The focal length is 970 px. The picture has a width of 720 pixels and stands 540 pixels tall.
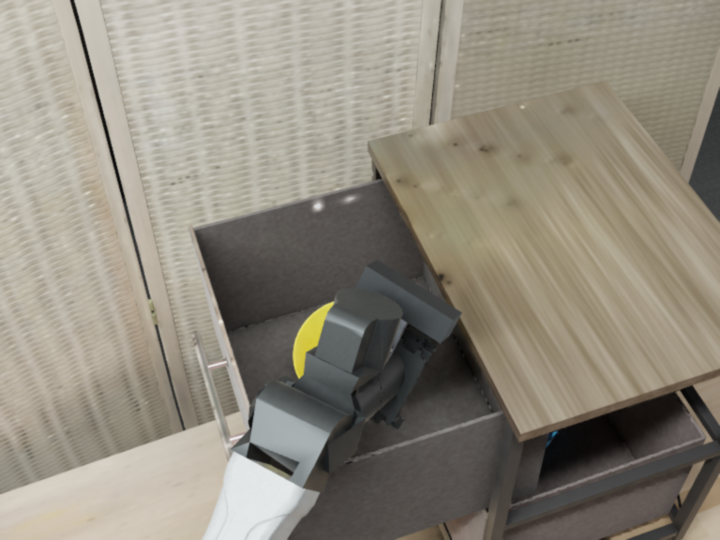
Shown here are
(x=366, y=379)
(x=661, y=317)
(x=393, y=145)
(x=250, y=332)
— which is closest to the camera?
(x=366, y=379)

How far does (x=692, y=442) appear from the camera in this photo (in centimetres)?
110.9

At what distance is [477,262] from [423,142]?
184 millimetres

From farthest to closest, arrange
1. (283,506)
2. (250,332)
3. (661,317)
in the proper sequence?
1. (250,332)
2. (661,317)
3. (283,506)

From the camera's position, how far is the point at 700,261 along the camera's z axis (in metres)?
0.979

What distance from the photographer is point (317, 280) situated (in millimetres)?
1189

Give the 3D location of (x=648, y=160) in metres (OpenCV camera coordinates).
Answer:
(0.319, -0.121, 1.072)

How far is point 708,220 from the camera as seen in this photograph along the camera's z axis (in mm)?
1014

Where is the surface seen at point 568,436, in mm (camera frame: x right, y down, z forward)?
(288, 230, 1339)

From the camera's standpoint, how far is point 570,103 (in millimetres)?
1135

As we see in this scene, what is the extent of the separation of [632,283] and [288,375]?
0.423 m

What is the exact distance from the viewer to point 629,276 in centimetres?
96.9

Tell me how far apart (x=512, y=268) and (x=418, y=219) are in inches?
4.50

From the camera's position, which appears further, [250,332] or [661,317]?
[250,332]

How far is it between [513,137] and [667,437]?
0.425 m

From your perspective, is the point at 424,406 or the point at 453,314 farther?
the point at 424,406

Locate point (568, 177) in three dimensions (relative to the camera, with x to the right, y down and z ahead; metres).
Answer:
(0.228, -0.101, 1.058)

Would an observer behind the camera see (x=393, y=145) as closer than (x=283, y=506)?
No

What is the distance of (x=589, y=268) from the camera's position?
3.201ft

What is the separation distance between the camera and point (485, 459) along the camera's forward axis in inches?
37.71

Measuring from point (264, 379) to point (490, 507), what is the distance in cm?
31.1

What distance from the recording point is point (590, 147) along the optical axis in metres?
1.087

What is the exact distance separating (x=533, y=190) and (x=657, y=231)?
0.135m
